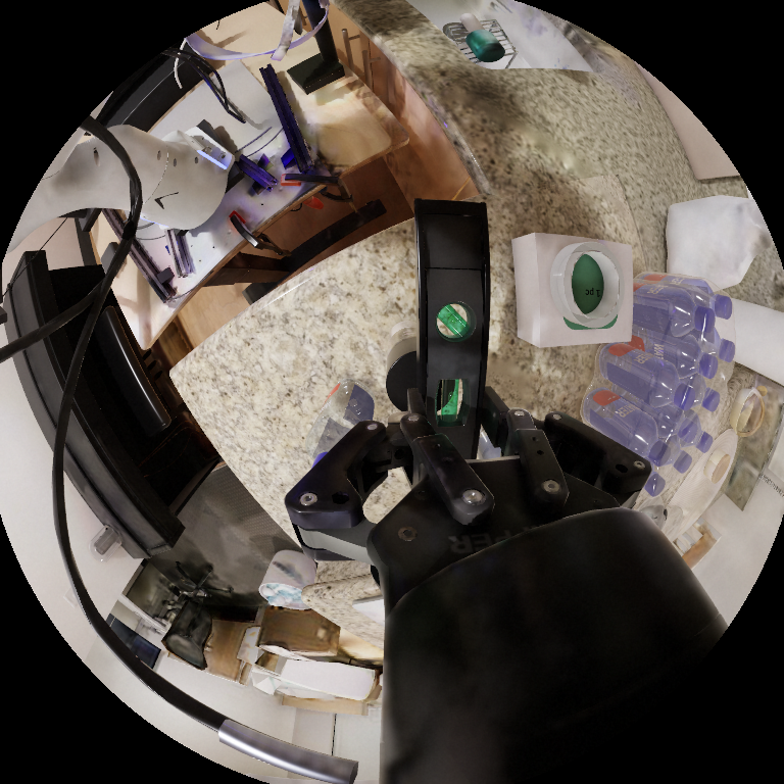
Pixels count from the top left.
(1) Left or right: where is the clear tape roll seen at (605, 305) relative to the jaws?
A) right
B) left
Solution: A) right
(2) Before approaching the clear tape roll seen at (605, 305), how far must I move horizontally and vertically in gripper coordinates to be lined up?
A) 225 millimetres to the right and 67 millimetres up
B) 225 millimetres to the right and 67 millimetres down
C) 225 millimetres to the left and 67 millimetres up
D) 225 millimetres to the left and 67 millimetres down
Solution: A) 225 millimetres to the right and 67 millimetres up
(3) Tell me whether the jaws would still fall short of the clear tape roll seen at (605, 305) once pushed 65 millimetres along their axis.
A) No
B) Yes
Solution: B) Yes
